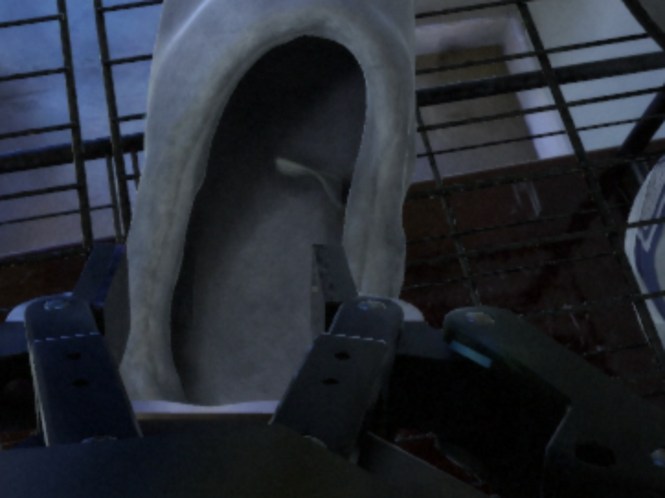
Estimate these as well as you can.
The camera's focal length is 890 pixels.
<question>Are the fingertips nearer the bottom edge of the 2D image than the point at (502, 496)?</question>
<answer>No</answer>
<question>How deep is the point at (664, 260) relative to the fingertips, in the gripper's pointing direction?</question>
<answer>Approx. 26.3 cm</answer>
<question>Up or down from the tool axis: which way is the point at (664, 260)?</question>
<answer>Down</answer>
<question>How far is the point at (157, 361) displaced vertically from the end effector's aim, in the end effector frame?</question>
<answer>Down by 4.9 cm</answer>
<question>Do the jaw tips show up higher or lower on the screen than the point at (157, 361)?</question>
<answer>Higher</answer>
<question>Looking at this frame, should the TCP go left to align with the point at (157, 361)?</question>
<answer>Yes</answer>
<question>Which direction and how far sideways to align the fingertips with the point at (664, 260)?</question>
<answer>Right by 23.6 cm</answer>
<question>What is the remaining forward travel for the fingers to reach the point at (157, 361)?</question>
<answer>Approx. 5.7 cm</answer>
